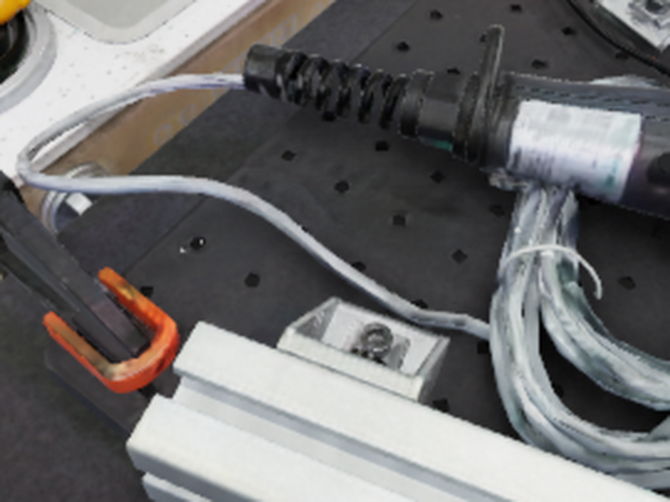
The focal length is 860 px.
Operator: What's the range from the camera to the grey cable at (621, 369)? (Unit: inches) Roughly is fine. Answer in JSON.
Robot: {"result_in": 9}
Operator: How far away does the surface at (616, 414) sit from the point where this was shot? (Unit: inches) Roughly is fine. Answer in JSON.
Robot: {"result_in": 10}
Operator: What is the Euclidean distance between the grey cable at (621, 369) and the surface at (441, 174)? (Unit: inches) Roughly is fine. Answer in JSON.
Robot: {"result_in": 4}
